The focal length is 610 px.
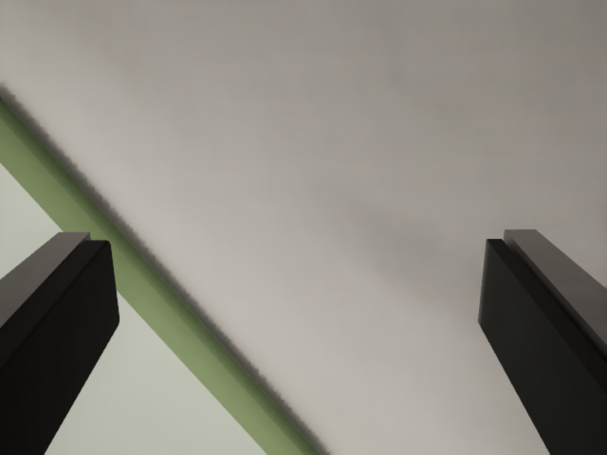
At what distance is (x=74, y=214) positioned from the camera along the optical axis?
132 millimetres

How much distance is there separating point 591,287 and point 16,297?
0.194 feet

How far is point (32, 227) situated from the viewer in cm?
13.2

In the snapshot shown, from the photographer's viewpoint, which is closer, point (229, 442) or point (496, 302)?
point (496, 302)

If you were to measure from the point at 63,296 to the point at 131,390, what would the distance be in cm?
8.2

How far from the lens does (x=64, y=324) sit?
6.4 centimetres

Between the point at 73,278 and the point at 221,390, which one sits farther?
the point at 221,390

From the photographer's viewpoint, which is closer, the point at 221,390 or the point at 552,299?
the point at 552,299

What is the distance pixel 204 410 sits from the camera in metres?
0.141

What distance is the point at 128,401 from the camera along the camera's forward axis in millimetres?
140

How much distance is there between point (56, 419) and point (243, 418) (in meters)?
0.084

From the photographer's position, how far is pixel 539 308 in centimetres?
6.1

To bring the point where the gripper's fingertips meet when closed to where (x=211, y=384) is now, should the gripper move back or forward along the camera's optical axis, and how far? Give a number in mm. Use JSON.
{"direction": "forward", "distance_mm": 58}

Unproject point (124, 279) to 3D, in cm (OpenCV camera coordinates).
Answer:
(-3.9, 1.1, 13.4)

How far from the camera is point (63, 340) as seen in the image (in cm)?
6.4

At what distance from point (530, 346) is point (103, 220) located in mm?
99

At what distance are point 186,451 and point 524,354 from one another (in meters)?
0.100

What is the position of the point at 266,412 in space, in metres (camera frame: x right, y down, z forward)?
(-0.008, 0.043, 0.143)

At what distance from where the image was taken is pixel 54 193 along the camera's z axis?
13.1cm

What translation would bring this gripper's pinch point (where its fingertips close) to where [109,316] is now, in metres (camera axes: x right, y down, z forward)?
(-0.024, 0.004, -0.003)

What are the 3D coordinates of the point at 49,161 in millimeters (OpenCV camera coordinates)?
(-55, -14, 132)

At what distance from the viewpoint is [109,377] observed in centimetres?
13.9

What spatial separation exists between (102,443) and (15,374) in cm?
9.8

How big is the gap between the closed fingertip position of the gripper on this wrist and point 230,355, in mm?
68

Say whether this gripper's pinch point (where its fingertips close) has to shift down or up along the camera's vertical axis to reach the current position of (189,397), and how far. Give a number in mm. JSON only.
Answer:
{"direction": "down", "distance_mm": 32}
